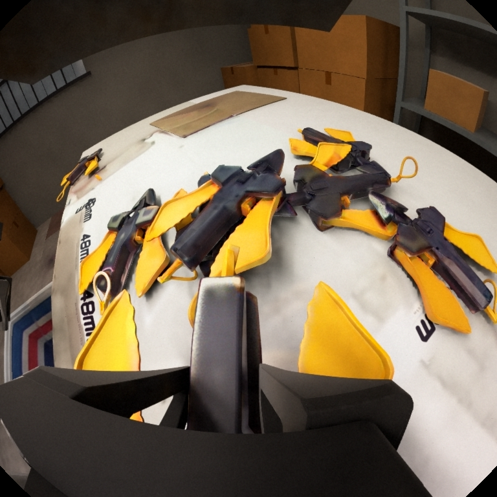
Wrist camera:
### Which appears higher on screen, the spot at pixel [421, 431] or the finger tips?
The finger tips

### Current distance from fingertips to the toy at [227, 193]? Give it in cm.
Roughly 20.1 cm

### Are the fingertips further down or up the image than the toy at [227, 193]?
Down

